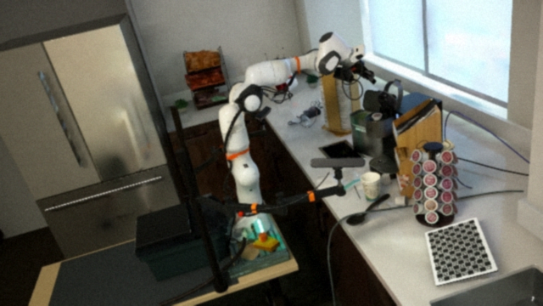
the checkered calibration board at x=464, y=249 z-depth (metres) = 1.52
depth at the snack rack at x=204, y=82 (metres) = 3.68
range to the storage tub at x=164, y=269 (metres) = 1.90
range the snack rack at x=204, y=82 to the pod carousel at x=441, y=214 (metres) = 2.46
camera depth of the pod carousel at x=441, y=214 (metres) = 1.76
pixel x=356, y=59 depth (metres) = 1.88
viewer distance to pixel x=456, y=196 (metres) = 1.70
